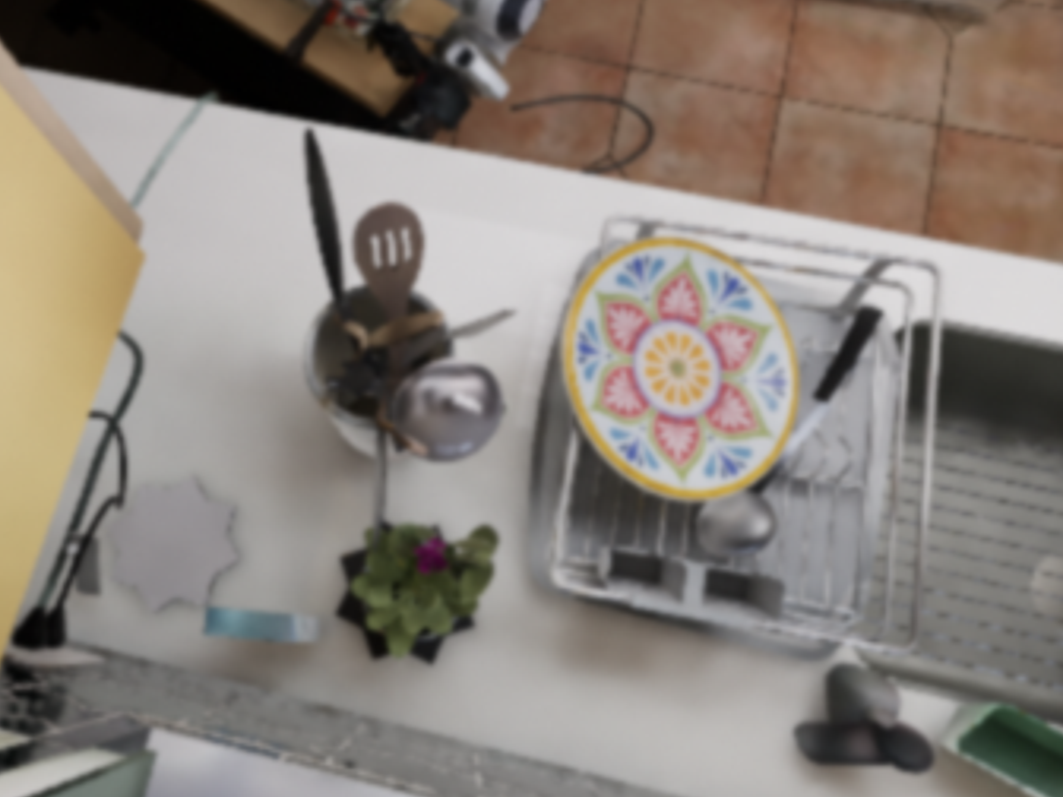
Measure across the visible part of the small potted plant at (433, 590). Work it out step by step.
Actual size ≈ 12.0 cm
Edges: (351, 587), (483, 592)
Apparent size = √((483 - 351)² + (592 - 587)²) = 132 px
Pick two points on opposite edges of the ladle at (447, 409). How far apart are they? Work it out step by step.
Actual size ≈ 8.7 cm
Edges: (395, 429), (502, 389)
Apparent size = √((502 - 395)² + (429 - 389)²) = 114 px
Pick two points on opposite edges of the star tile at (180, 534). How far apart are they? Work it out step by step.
Actual size ≈ 11.8 cm
Edges: (139, 589), (208, 498)
Apparent size = √((208 - 139)² + (589 - 498)²) = 114 px
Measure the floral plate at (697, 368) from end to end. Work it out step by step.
Actual size ≈ 26.2 cm
Edges: (618, 247), (740, 489)
Apparent size = √((740 - 618)² + (489 - 247)²) = 271 px
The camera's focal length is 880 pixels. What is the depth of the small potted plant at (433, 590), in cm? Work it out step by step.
Depth = focal length × actual size / apparent size = 880 × 12.0 / 132 = 80.0 cm
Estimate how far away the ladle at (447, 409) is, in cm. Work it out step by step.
Depth = focal length × actual size / apparent size = 880 × 8.7 / 114 = 67.2 cm
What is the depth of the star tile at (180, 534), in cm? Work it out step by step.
Depth = focal length × actual size / apparent size = 880 × 11.8 / 114 = 91.1 cm
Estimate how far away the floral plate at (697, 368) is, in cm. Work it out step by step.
Depth = focal length × actual size / apparent size = 880 × 26.2 / 271 = 85.1 cm
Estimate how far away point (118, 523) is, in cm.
94.3
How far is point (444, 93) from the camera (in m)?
1.143
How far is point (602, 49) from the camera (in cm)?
214.1
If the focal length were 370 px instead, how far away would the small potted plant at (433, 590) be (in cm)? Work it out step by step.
Depth = focal length × actual size / apparent size = 370 × 12.0 / 132 = 33.6 cm
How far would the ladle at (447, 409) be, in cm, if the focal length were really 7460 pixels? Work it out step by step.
Depth = focal length × actual size / apparent size = 7460 × 8.7 / 114 = 569.3 cm
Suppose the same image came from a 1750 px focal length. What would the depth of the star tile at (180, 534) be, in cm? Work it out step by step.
Depth = focal length × actual size / apparent size = 1750 × 11.8 / 114 = 181.1 cm
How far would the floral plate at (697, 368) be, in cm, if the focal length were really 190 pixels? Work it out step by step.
Depth = focal length × actual size / apparent size = 190 × 26.2 / 271 = 18.4 cm
